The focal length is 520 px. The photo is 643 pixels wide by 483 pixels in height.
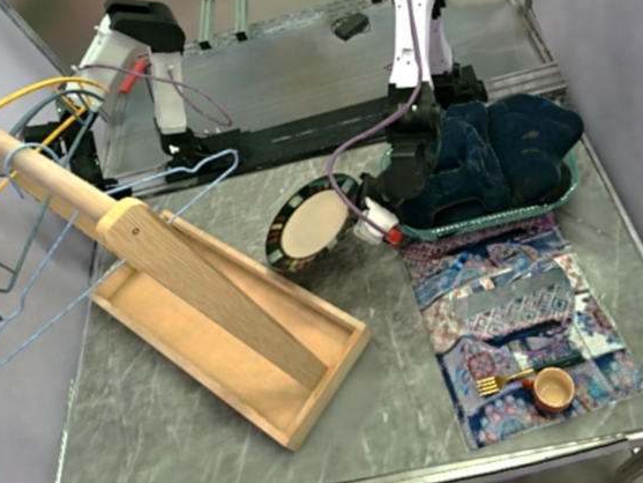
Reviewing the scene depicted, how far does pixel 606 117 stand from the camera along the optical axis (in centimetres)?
94.6

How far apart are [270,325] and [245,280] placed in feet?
1.35

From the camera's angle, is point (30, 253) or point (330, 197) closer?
point (330, 197)

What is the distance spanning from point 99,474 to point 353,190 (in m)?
0.68

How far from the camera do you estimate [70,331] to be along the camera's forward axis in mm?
1178

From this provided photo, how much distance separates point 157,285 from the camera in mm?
1188

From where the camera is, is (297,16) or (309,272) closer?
(309,272)

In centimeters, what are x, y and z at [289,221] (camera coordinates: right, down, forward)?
(-5.9, -4.3, 108.2)

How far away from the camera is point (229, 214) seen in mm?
1238

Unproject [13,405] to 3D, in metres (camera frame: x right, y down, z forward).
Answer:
(-0.529, 0.283, 1.009)

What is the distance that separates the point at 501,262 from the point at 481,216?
0.10 meters

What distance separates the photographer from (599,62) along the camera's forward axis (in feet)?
3.03

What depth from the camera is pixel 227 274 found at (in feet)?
3.76

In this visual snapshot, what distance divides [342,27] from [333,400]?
3.327 ft

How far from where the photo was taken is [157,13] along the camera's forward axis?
1.03m

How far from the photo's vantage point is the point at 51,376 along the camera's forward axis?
110.0 cm

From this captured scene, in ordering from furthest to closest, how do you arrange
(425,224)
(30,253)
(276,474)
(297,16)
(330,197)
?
(297,16) > (30,253) > (330,197) > (425,224) > (276,474)
